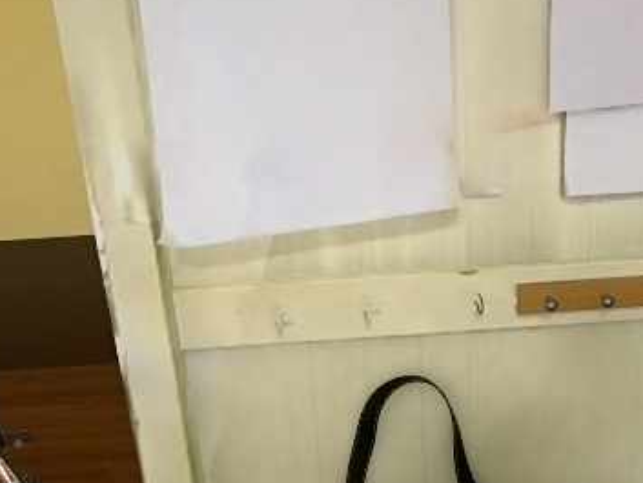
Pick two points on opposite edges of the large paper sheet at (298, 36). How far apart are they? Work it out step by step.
Real span ≈ 37.7 cm
Edges: (144, 45), (449, 28)
Apparent span = sqrt((449 - 144)^2 + (45 - 28)^2) = 305 px
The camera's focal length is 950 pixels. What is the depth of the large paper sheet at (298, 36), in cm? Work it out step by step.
Depth = focal length * real span / apparent span = 950 * 37.7 / 305 = 117.4 cm
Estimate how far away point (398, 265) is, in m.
1.351
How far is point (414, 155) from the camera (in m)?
1.223
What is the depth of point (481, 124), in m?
1.270
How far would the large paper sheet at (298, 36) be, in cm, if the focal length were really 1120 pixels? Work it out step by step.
Depth = focal length * real span / apparent span = 1120 * 37.7 / 305 = 138.4 cm
